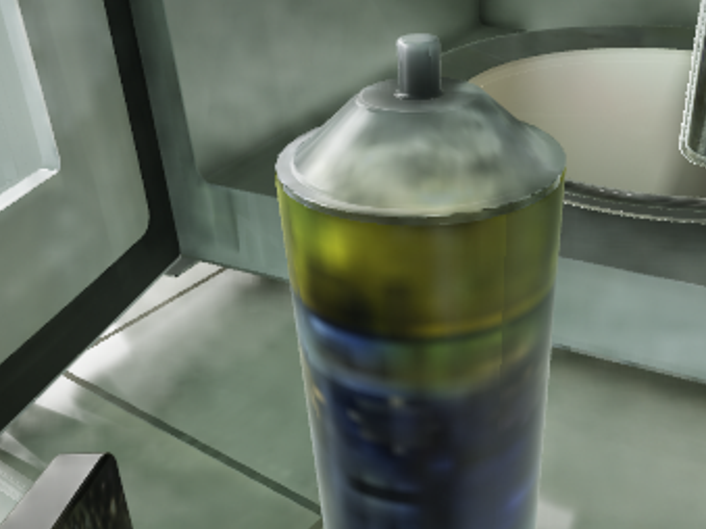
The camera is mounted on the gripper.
### Of the point at (598, 402) and the point at (225, 142), which lies nearer to the camera?
1) the point at (225, 142)
2) the point at (598, 402)
2

### Of the point at (334, 11) and the point at (700, 390), which lies nearer to the camera?
1) the point at (334, 11)
2) the point at (700, 390)
2

### Of the point at (7, 203) and the point at (419, 132), which lies nearer to the camera?
1) the point at (7, 203)
2) the point at (419, 132)
2

### At what distance from the camera does the point at (569, 230) appear?
1) 12.7 inches
2) 24.2 inches
1

### Find the distance between the point at (225, 142) and the point at (598, 402).
1) 8.3 inches
2) 4.9 inches
1

### For the log: distance between the point at (700, 390) and the point at (569, 230)?
1) 6.9 inches
2) 3.4 inches
2

